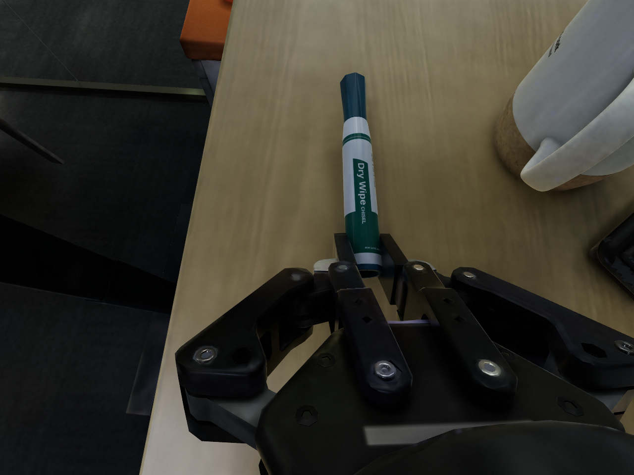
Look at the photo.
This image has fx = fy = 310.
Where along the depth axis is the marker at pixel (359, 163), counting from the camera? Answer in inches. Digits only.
6.9
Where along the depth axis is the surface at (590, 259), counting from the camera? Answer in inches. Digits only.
8.3
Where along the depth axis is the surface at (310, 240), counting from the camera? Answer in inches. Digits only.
8.3
